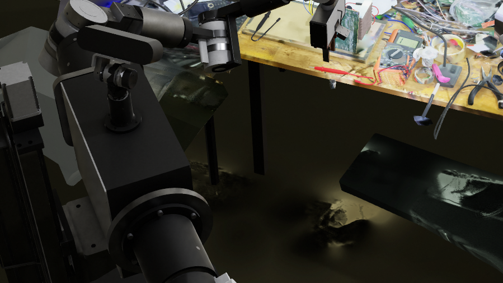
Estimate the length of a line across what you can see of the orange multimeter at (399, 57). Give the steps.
Physical size ≈ 9.6 cm
Endpoints: (383, 49), (415, 66)
Size in pixels = sqrt((415 - 383)^2 + (66 - 49)^2) = 36 px
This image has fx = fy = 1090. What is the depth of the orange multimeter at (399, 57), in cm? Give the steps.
Depth = focal length * physical size / size in pixels = 1090 * 9.6 / 36 = 290.7 cm
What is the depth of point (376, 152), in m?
3.021
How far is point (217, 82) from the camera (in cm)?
301.3
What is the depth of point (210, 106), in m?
2.943
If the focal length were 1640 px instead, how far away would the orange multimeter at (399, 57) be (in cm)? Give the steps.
Depth = focal length * physical size / size in pixels = 1640 * 9.6 / 36 = 437.3 cm
